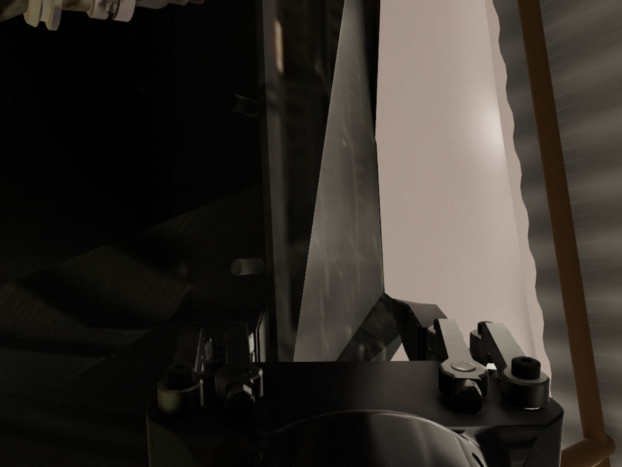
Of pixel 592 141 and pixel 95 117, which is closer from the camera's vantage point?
pixel 95 117

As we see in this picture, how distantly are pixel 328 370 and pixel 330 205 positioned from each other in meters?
0.126

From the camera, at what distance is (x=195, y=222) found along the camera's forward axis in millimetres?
346

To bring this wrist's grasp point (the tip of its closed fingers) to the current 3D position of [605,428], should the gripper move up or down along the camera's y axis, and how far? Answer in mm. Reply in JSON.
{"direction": "down", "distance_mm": 530}

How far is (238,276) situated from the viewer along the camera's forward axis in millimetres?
345

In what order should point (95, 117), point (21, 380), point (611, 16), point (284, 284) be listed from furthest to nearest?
1. point (611, 16)
2. point (95, 117)
3. point (21, 380)
4. point (284, 284)

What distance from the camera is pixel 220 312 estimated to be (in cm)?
34.8

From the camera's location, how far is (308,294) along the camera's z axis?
223 millimetres

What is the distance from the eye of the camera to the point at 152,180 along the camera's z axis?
25.70 inches

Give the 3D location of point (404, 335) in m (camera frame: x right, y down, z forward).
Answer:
(0.036, 0.040, 0.202)

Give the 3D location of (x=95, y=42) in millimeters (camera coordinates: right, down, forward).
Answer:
(-251, -221, 601)

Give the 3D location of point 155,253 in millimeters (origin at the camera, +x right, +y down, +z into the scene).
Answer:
(-107, 14, 355)

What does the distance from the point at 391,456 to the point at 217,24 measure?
64.3cm

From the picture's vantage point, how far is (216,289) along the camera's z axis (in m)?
0.349

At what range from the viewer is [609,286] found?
56.64 inches

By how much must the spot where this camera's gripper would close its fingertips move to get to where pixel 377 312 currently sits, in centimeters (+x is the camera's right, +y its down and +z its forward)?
(2.9, 1.4, 7.1)

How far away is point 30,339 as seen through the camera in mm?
375

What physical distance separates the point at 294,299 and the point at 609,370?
1.575 meters

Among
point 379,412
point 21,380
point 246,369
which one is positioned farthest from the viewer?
point 21,380

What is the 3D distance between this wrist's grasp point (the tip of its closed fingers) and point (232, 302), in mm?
133

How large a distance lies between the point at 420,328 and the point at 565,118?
1.554m

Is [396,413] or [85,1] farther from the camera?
[85,1]

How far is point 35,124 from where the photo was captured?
1.821 ft

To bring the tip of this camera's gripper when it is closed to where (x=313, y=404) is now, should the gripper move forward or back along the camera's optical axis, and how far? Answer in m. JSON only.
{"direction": "back", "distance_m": 0.115}

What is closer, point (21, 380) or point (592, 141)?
point (21, 380)

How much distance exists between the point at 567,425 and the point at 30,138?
1659 mm

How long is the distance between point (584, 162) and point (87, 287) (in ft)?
4.854
